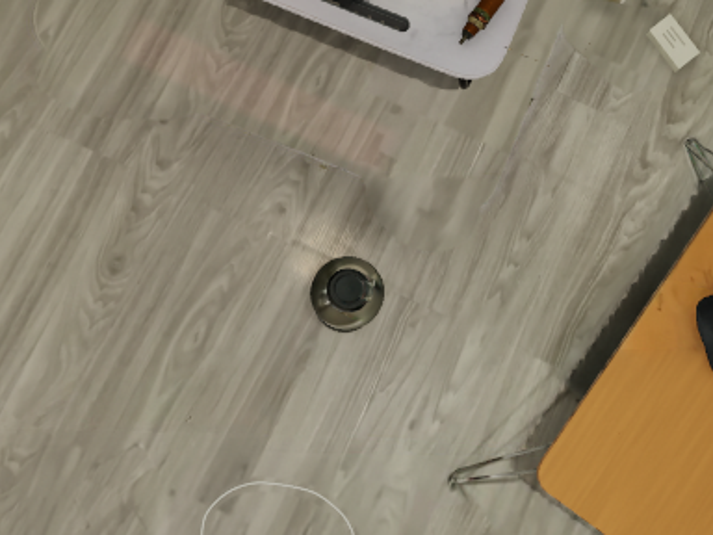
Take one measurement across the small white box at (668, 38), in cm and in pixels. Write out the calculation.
Physical span ≈ 9.0 cm
Edge pixels: (657, 23), (688, 63)
Span in pixels = sqrt((688 - 657)^2 + (63 - 23)^2) = 51 px
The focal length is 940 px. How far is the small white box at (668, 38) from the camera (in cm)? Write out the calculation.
Depth = focal length * physical span / span in pixels = 940 * 9.0 / 51 = 165.9 cm
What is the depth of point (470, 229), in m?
1.633
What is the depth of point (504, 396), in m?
1.597
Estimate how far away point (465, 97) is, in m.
1.664
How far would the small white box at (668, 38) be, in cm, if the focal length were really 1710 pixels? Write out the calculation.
Depth = focal length * physical span / span in pixels = 1710 * 9.0 / 51 = 301.8 cm
